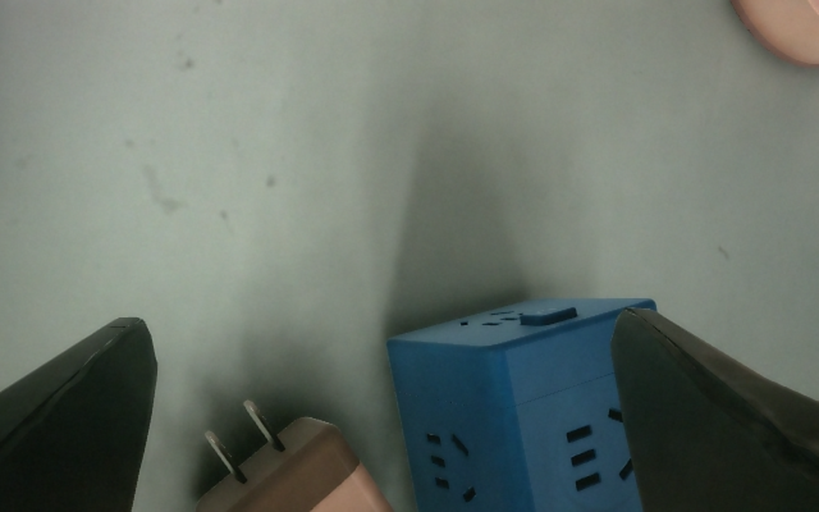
Input: I want to know the distance between the gripper fingertips and the point at x=242, y=49. Reply in plain English.
Output: 0.137 m, roughly.
Input: Looking at the image, does the point at x=609, y=481 sit to the right of the end effector?
Output: yes
Input: fingertips—the point at x=650, y=288 distance? Reply in plain English.
Output: Roughly 0.202 m.
